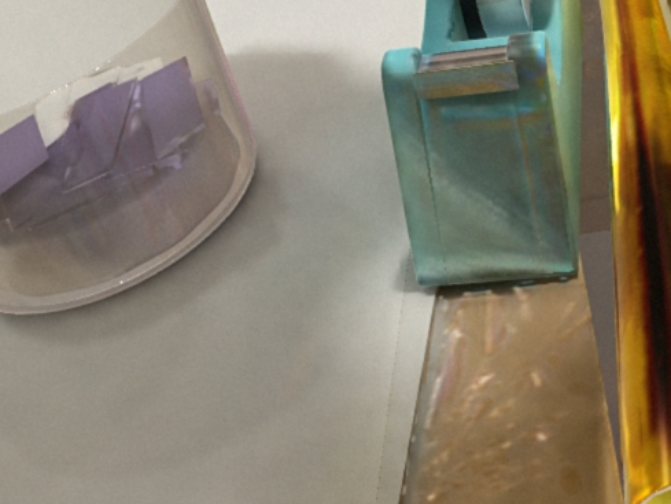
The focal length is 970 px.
Q: Which one is closer up, the light blue tape dispenser located at x=465, y=186 or the spot at pixel x=618, y=161?
A: The spot at pixel x=618, y=161
Q: Tell me the distance from the viewpoint to the clear plastic tub located at x=117, y=67. Give it in cm.
A: 30.8 cm
Q: Depth of the spot at pixel x=166, y=337 from the viewer? Give it in cm.
A: 31.7 cm
Q: Please report the distance between the lens and the spot at pixel x=668, y=6. Give it in cm.
A: 28.9 cm
